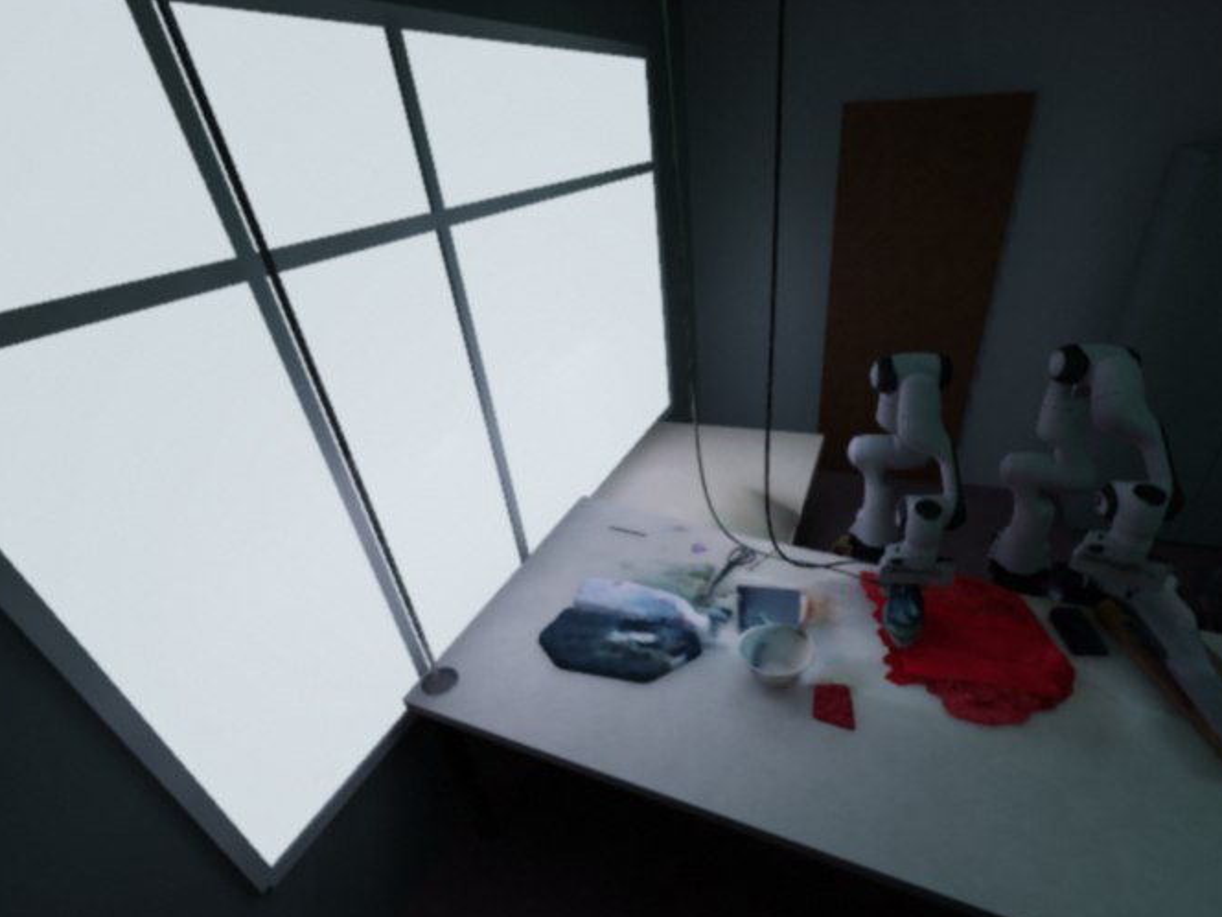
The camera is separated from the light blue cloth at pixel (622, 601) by 1.94 metres.
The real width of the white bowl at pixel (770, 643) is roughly 0.17 metres.
